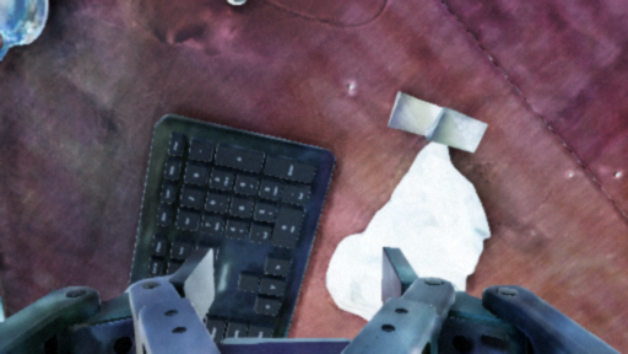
Q: Nearer to camera: the point at [588, 150], or the point at [400, 287]?
A: the point at [400, 287]
Q: Compute the depth of the point at [164, 241] in camera coordinates.
A: 34.4 centimetres
Q: How far from the camera would you say the point at [239, 200] is?
A: 34.2 centimetres
Q: Work out how far the point at [225, 285] is from the camera's viewpoint.
A: 36.8 centimetres
